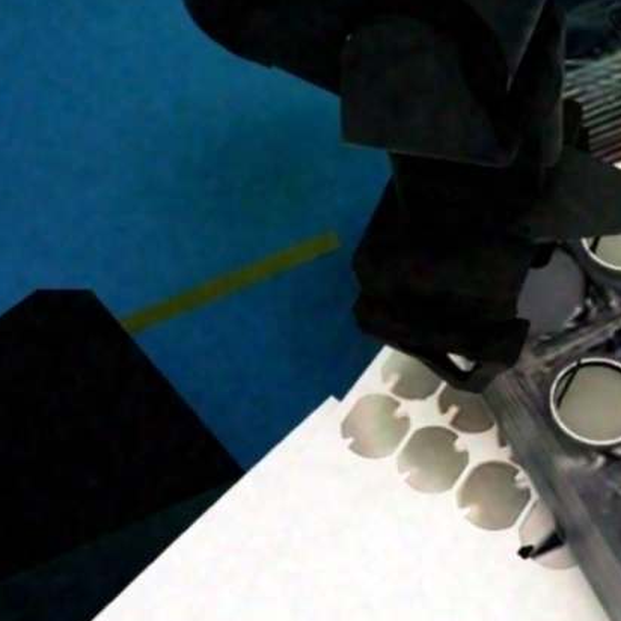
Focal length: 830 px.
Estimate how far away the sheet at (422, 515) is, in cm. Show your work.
True size ~ 14.5 cm
Opposite edges: (328, 616), (500, 434)
Apparent size = sqrt((500 - 328)**2 + (616 - 434)**2) = 250 px
Distance from the camera = focal length * true size / apparent size = 830 * 14.5 / 250 = 48.1 cm
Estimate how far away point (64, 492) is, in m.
1.138
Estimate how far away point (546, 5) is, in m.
0.279
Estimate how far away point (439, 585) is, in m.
0.464
